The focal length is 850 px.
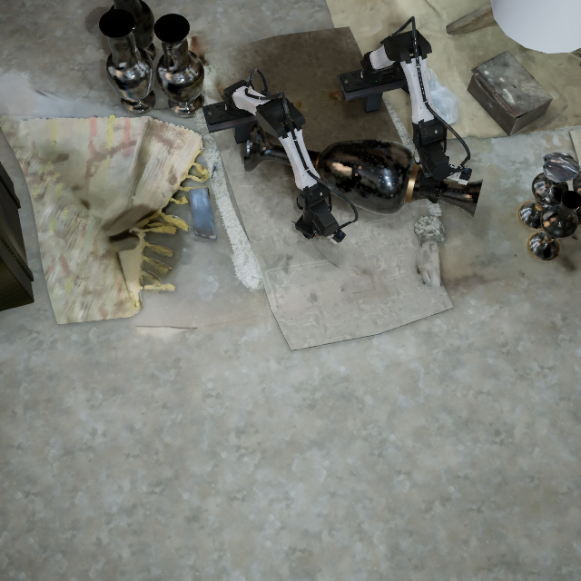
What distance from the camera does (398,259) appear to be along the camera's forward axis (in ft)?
8.818

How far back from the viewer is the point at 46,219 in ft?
8.988

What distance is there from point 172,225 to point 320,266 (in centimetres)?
49.3

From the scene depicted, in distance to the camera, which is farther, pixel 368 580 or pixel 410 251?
pixel 410 251

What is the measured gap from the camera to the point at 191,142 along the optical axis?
9.337ft

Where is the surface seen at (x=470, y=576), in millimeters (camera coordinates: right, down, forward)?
(496, 786, 2348)

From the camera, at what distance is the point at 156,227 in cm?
271.8

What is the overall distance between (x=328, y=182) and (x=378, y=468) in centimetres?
88.0

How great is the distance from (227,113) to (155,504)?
3.963 feet

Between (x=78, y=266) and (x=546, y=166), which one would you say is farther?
(x=78, y=266)

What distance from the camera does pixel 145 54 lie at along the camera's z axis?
273.0cm

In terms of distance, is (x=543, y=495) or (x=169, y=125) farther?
(x=169, y=125)

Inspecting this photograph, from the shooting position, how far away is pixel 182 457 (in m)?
2.465

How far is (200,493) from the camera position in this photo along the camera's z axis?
2.427 meters

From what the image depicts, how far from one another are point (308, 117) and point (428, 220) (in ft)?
1.793

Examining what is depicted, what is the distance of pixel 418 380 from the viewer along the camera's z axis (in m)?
2.552

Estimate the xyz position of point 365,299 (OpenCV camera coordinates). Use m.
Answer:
(0.232, 0.027, 2.639)

